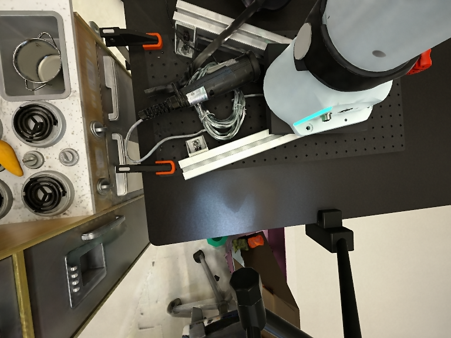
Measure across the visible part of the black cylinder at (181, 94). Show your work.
Real span ≈ 24.7 cm
Edge pixels: (138, 113), (258, 63)
Span in pixels = sqrt((258 - 138)^2 + (113 - 63)^2) = 130 px
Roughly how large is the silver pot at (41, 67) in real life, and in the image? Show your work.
Real span ≈ 14.3 cm
Edge pixels: (34, 37), (40, 87)
Span in pixels = sqrt((40 - 34)^2 + (87 - 37)^2) = 50 px
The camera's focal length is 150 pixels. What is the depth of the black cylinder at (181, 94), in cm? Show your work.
Depth = focal length * real span / span in pixels = 150 * 24.7 / 130 = 28.5 cm
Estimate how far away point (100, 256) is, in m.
0.485
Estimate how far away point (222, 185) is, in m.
0.352
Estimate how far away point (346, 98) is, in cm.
20.8
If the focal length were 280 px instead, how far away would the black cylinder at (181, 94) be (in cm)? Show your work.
Depth = focal length * real span / span in pixels = 280 * 24.7 / 130 = 53.2 cm
